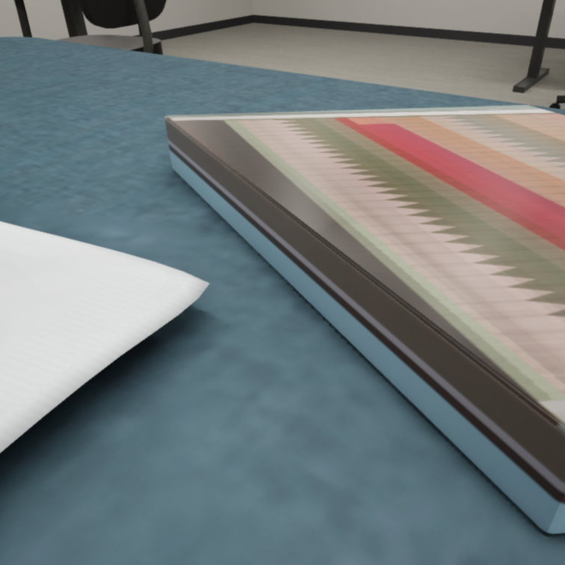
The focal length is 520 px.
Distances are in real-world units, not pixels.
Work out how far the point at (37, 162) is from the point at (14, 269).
4.9 inches
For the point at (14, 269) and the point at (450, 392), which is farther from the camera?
the point at (14, 269)
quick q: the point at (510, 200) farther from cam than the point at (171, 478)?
yes
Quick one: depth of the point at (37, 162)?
9.2 inches
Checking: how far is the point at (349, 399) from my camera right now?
4.3 inches
